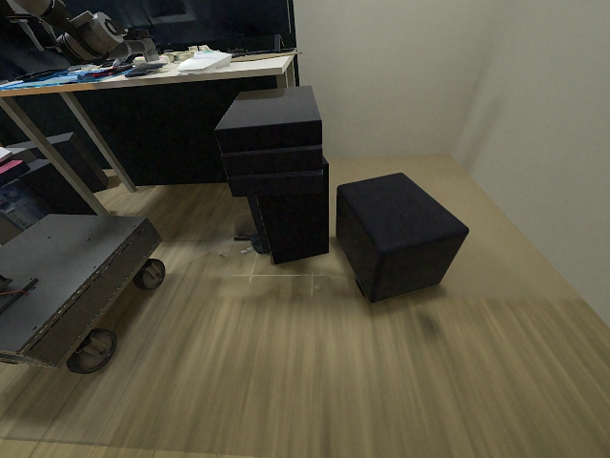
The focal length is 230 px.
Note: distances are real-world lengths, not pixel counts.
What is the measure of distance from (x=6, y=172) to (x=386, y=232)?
192.3 cm

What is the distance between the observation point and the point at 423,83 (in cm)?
162.0

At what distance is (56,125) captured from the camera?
195.0 cm

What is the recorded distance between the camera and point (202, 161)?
5.739 ft

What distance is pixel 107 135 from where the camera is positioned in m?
1.65

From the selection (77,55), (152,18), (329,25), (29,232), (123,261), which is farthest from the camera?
(329,25)

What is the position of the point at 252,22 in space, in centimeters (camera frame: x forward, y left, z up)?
(104.5, 24.2, 94.3)

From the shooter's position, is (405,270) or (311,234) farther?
(311,234)

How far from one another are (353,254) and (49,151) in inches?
69.46

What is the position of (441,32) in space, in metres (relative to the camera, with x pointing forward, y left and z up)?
(1.433, -0.857, 1.227)

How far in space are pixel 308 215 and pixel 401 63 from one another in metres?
1.34

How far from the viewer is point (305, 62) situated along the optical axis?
157.1 cm

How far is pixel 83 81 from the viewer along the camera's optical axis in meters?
0.84

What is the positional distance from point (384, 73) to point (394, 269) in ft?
4.77

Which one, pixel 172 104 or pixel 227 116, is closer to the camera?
pixel 227 116

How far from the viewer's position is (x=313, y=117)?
2.108 ft

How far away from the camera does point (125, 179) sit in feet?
5.83
